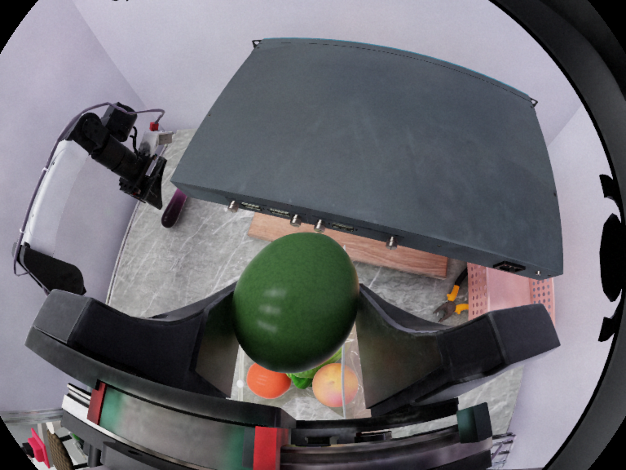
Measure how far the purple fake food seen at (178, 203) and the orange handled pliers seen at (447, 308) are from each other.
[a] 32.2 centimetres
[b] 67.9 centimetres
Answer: b
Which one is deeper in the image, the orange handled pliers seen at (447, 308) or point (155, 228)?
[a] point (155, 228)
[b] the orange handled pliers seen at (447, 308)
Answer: a
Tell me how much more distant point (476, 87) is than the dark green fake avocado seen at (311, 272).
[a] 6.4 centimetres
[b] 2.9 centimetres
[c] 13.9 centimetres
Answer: c
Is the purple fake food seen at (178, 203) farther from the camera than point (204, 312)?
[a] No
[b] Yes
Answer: b
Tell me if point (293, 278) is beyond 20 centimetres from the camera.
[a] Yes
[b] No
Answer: b
